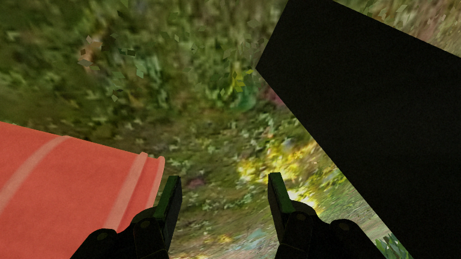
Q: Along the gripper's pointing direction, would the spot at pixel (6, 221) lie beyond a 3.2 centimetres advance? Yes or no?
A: Yes
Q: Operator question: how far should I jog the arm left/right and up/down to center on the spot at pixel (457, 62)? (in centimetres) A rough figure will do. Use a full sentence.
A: To center the spot at pixel (457, 62) on the tool axis, the gripper moves 18 centimetres right and 8 centimetres up.
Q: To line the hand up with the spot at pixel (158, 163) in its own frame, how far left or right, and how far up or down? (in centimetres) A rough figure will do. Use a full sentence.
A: The in-plane displacement from the gripper axis to the spot at pixel (158, 163) amounts to 12 centimetres left and 11 centimetres down.
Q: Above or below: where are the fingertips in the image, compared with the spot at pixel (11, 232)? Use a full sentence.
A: In the image, the fingertips are above the spot at pixel (11, 232).
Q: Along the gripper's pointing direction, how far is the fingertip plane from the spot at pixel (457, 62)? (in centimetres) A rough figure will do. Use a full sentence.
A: The gripper's remaining advance to be level with the spot at pixel (457, 62) is 3 centimetres.
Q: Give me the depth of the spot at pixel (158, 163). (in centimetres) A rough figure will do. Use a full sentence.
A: The spot at pixel (158, 163) is at a depth of 38 centimetres.
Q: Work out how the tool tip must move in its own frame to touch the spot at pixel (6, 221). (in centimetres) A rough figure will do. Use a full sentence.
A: In the end effector's own frame, reaching the spot at pixel (6, 221) takes a move of 25 centimetres left, 10 centimetres down and 6 centimetres forward.
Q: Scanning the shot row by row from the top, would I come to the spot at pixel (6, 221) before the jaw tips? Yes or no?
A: No.
